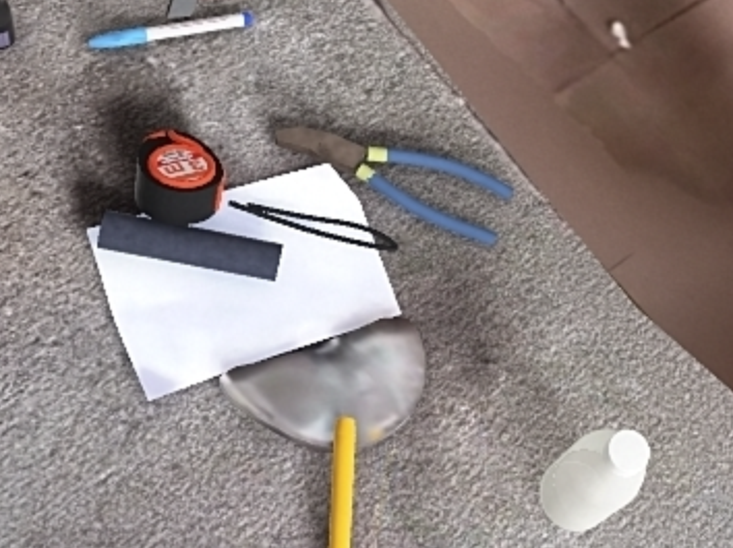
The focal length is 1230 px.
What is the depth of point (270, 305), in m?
0.991
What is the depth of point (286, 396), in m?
0.947
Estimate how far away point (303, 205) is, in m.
1.037
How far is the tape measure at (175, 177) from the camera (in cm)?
93.3
